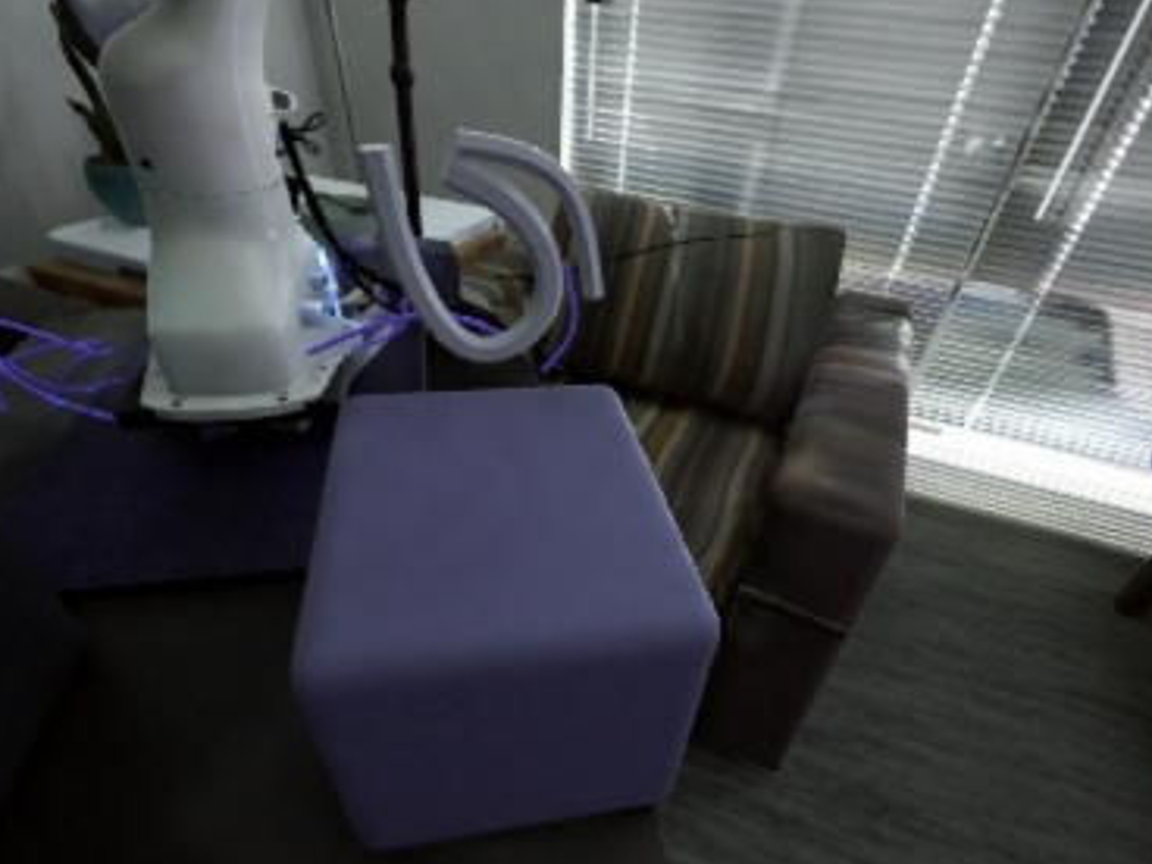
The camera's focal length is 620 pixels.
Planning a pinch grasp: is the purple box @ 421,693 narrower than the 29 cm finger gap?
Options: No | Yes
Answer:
Yes
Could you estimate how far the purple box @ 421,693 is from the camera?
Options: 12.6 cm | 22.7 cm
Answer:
22.7 cm
